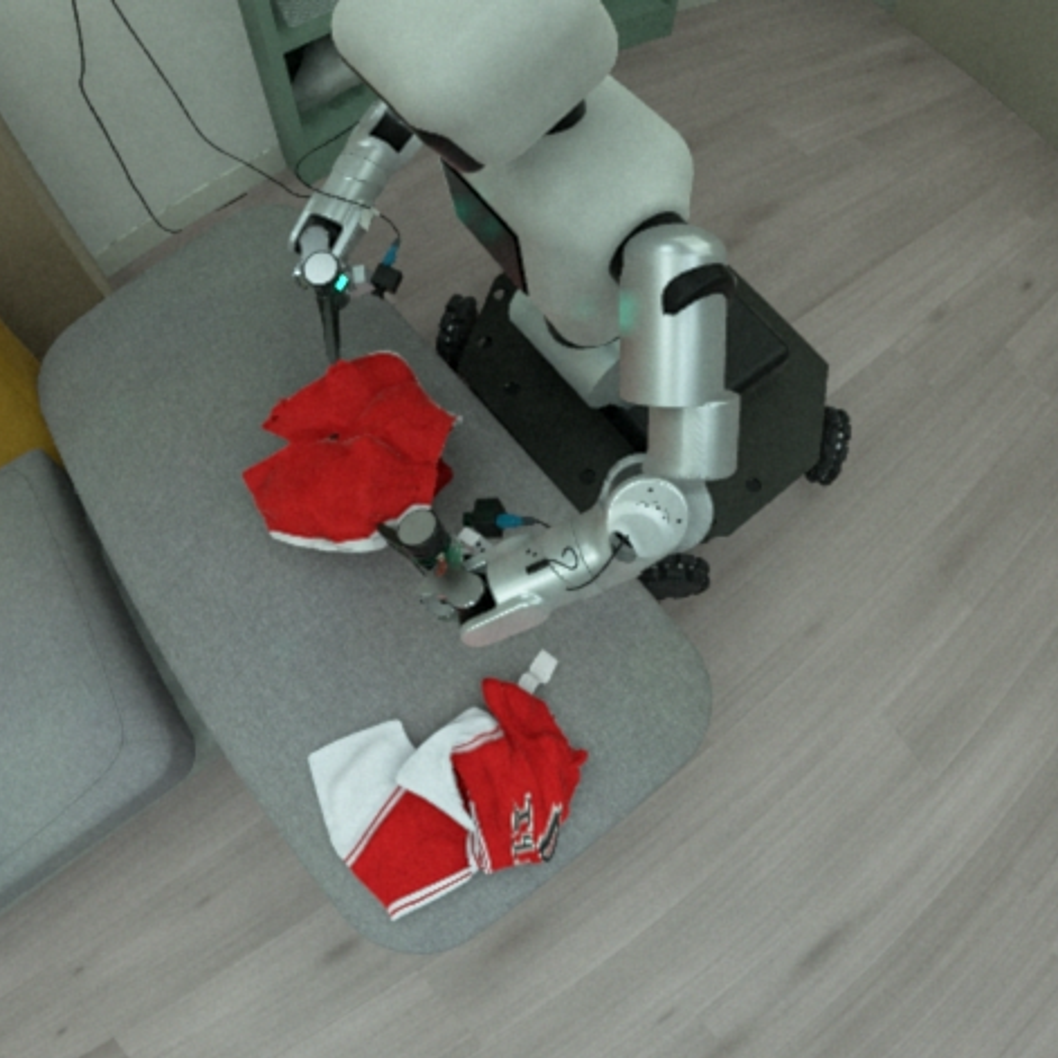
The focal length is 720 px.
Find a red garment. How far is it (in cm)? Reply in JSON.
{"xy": [313, 490], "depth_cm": 78.5}
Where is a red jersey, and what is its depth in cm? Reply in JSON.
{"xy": [394, 827], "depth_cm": 76.7}
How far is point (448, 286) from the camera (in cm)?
145.7
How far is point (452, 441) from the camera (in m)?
0.941
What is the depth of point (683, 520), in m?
0.598
